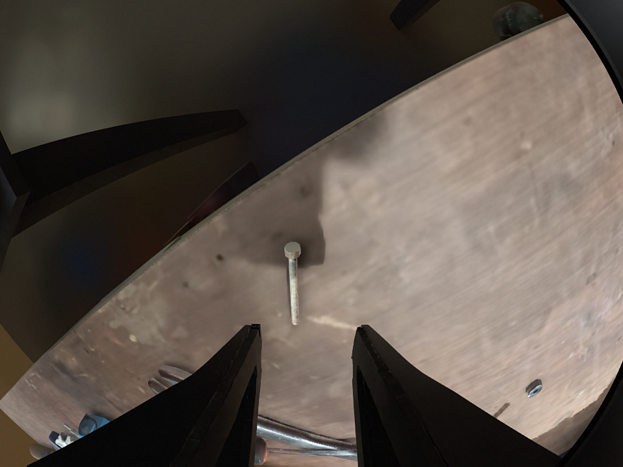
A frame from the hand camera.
How far away does the screwdriver near 260,456 sit from the point where this was shot? Tell me briefly.
Answer: From where the picture was taken, the screwdriver near 260,456 is about 6.9 inches away.
The bolt near 294,252 is less than 2 inches from camera, true?
Answer: No
how far away is pixel 402,362 from the camera in this shot
Tell me briefly.
Answer: Looking through the camera, pixel 402,362 is about 2.6 inches away.
